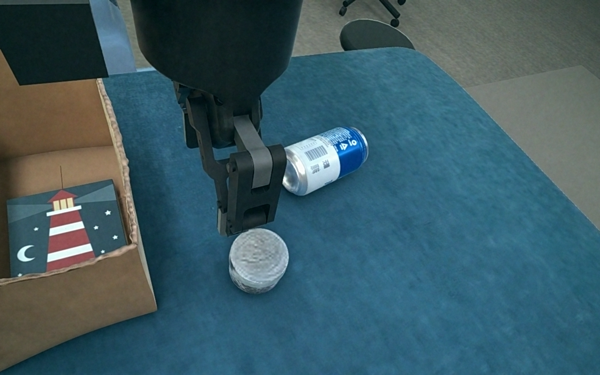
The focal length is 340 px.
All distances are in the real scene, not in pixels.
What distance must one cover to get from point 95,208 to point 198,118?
245 millimetres

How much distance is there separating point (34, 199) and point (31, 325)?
6.21 inches

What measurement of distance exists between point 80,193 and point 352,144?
0.31 meters

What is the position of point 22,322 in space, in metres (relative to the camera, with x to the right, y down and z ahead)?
(-0.187, 0.091, 0.233)

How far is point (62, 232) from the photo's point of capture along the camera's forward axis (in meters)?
0.34

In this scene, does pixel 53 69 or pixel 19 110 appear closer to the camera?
pixel 53 69

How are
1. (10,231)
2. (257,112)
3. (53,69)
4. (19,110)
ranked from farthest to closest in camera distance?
(19,110) → (10,231) → (257,112) → (53,69)

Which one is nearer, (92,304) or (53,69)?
(53,69)

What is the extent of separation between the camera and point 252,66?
14.8 cm

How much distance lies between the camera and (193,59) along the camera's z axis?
14.0cm

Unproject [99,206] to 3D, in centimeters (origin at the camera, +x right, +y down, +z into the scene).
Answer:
(-21.0, 2.0, 36.0)

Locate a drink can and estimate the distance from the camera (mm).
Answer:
(344, 154), 431 mm

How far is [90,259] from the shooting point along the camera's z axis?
0.20 meters

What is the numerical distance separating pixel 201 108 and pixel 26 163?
0.33 m

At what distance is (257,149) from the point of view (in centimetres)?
15.8

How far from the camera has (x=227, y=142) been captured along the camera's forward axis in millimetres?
178

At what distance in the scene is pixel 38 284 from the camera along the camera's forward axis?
7.78 inches

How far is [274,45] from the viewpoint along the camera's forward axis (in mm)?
147
